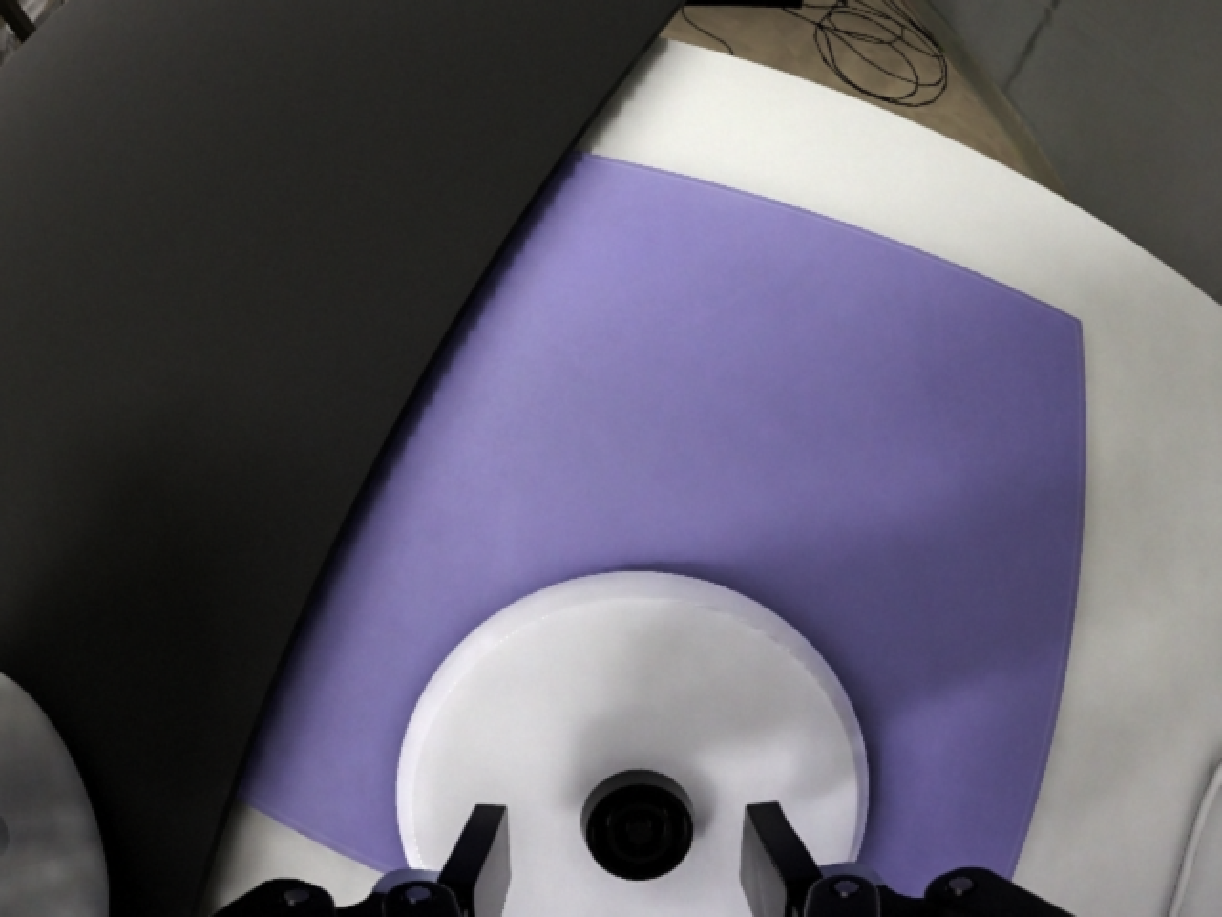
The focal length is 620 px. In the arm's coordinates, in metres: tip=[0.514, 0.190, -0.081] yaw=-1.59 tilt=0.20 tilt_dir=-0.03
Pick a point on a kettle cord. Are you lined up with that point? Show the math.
Kettle cord: pixel (1186, 862)
Where the gripper would land: (624, 821)
Error right in the image ≈ 0.230 m
Error up in the image ≈ -0.070 m
Image right, in the arm's axes = (cos(yaw), sin(yaw)) = (cos(-1.59), sin(-1.59)) = (-0.019, -1.000)
Image up, in the arm's axes = (-sin(yaw), cos(yaw)) = (1.000, -0.019)
Move = error right × image right + error up × image up = 0.230 × (-0.019, -1.000) + (-0.070) × (1.000, -0.019) = (-0.074, -0.229) m
Goal = tip + move = (0.514, 0.190) + (-0.074, -0.229) = (0.440, -0.039) m
Distance to move = √((-0.074)² + (-0.229)²) = 0.241 m
Lined up (within 0.02 m)? 0.241 ≥ 0.02, so no
